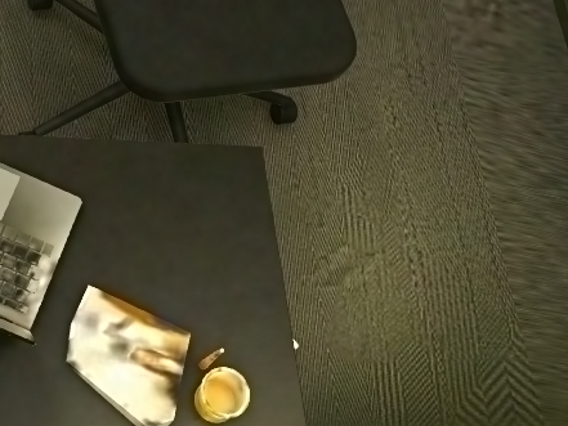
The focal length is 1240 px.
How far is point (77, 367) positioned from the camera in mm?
1570

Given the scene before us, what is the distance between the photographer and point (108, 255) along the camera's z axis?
166.5cm

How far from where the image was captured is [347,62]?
2.313 metres

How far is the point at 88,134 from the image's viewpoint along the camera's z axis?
2.580 metres

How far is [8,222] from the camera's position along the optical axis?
5.302 feet

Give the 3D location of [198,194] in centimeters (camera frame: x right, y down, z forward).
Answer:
(-12.1, -2.6, 176.0)

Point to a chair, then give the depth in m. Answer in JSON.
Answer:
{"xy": [224, 22], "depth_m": 2.241}

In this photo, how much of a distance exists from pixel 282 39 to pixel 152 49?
0.257 metres

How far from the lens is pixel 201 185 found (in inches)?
69.59

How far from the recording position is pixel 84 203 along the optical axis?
1.684 metres

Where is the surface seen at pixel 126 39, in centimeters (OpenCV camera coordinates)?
(-27.3, -30.3, 214.4)

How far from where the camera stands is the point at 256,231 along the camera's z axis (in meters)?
1.771
